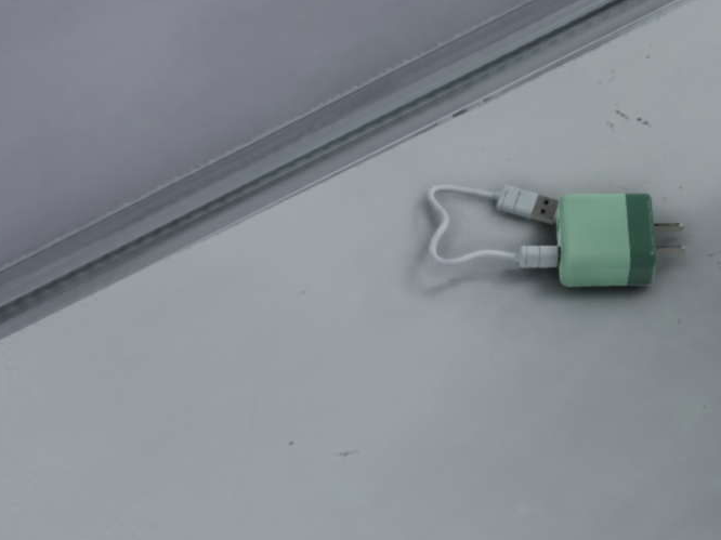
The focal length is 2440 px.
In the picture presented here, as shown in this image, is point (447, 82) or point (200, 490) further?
point (447, 82)

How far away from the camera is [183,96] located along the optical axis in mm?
1190

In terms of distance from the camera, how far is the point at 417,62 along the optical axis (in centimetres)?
128.7

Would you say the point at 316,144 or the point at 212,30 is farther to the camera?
the point at 316,144

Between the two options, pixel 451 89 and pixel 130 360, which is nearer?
pixel 130 360

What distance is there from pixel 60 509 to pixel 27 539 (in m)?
0.021

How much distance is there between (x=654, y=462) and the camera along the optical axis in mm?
1144

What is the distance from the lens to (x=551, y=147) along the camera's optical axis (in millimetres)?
1233

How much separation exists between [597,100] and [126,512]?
32.5 centimetres

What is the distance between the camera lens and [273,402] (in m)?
1.162

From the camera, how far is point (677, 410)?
1158mm

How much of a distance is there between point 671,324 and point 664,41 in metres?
0.167

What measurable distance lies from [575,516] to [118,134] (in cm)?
28.7

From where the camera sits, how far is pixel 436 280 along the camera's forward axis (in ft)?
3.919

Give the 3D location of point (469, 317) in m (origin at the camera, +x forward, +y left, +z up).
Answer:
(1.184, -0.053, -0.023)

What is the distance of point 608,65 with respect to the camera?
4.126ft

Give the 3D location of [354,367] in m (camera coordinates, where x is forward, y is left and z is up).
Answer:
(1.171, 0.003, -0.047)
